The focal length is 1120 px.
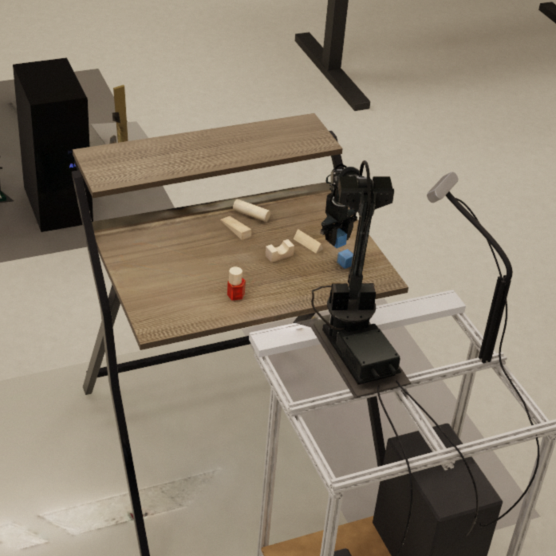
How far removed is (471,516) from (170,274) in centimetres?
85.1

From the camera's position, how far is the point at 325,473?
213.4 cm

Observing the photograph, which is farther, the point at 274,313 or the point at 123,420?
the point at 123,420

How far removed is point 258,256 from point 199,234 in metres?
0.159

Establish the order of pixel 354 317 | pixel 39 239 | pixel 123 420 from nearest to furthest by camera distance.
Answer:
pixel 354 317 → pixel 123 420 → pixel 39 239

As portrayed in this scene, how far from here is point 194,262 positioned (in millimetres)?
2577

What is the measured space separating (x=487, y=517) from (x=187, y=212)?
1.007 m

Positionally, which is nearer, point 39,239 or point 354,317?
point 354,317

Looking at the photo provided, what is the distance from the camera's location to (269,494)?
2534 millimetres

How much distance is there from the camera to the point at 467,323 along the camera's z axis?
2.515m

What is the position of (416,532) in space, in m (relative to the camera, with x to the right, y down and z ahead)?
(0.305, 0.563, 2.473)

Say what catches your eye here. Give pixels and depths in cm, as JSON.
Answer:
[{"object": "wooden cylinder", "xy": [250, 208], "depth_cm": 271.4}, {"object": "wooden block", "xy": [289, 247], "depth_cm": 259.9}]

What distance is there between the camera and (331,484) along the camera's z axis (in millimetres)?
2105

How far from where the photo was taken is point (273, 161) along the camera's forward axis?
269.5cm

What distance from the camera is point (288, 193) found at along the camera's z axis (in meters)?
2.821

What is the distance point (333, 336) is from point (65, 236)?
1683 mm

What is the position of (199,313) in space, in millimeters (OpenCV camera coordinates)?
(-173, 78, 2438)

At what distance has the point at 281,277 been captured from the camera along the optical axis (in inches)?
100.65
